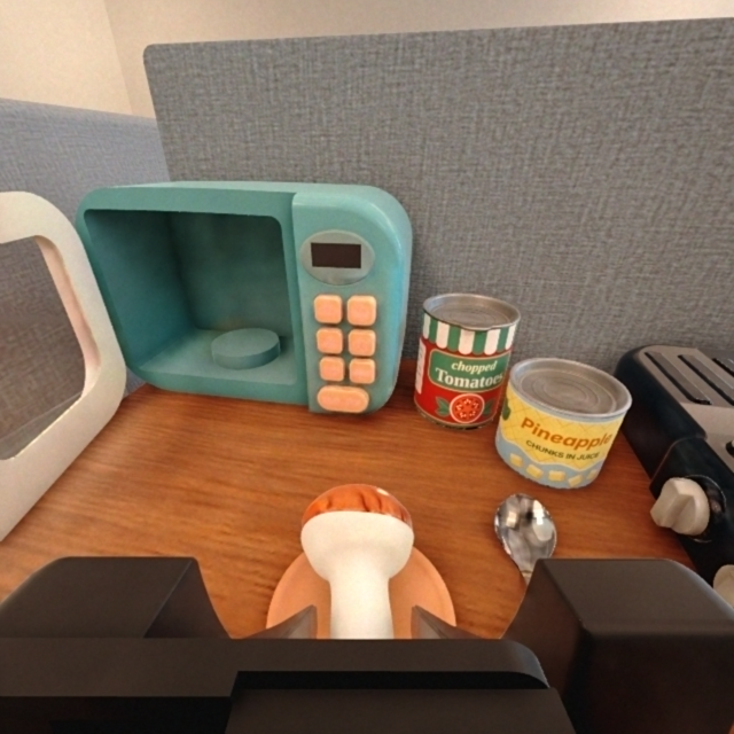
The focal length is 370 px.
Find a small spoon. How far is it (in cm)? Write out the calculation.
Pixel: (523, 516)
Opposite edges: (504, 550), (552, 519)
Size in pixels = √((552 − 504)² + (550 − 519)²) = 57 px
True size ≈ 3.1 cm
Distance = focal length × true size / size in pixels = 370 × 3.1 / 57 = 20.1 cm
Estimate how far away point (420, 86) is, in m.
0.26
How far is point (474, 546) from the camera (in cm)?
19.1
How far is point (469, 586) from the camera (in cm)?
17.3
